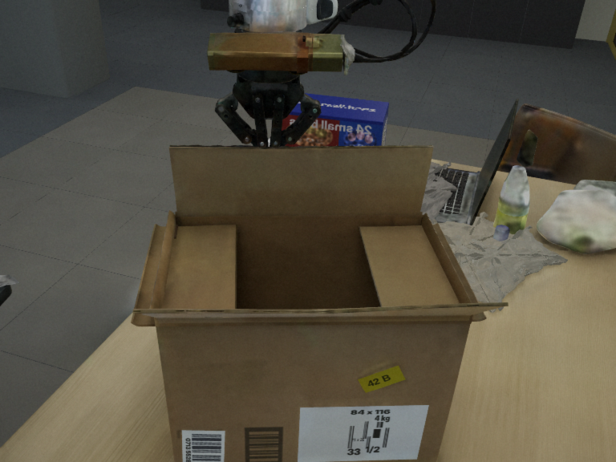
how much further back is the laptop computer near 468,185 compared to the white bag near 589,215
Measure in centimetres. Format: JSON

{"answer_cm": 19.2}

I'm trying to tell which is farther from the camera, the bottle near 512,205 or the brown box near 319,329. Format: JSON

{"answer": "bottle"}

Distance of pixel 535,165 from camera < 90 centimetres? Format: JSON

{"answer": false}

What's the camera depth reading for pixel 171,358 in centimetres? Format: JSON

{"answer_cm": 61.6}

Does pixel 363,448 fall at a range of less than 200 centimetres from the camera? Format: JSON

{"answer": true}

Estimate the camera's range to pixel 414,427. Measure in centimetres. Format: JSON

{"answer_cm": 69.5}

